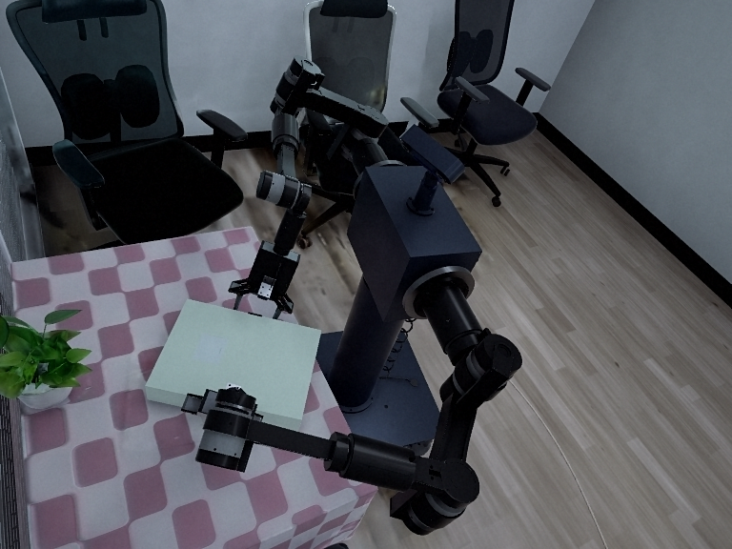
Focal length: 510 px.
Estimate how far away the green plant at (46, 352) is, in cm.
99.8
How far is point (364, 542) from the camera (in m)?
1.71
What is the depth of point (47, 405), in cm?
99.6
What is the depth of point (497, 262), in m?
2.84
